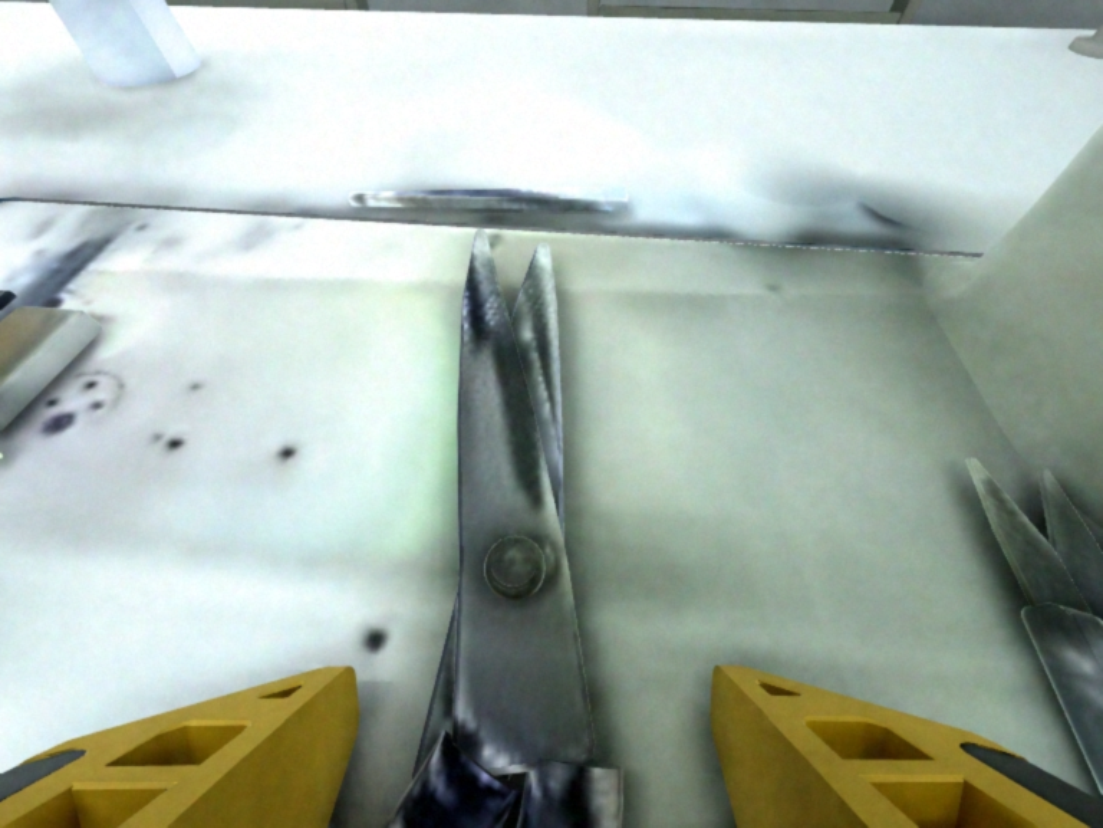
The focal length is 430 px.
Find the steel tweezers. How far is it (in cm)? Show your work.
Position in the image: (365, 199)
Edge pixels: (349, 199), (627, 199)
Size in pixels = 627 - 349 = 278 px
Actual size ≈ 11.7 cm
Depth = focal length × actual size / size in pixels = 430 × 11.7 / 278 = 18.1 cm
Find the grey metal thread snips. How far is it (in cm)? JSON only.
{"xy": [1053, 585], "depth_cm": 9.0}
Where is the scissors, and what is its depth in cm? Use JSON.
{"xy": [533, 696], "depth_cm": 7.4}
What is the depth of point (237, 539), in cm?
10.2
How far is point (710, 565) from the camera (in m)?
0.10
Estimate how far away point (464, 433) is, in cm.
10.4
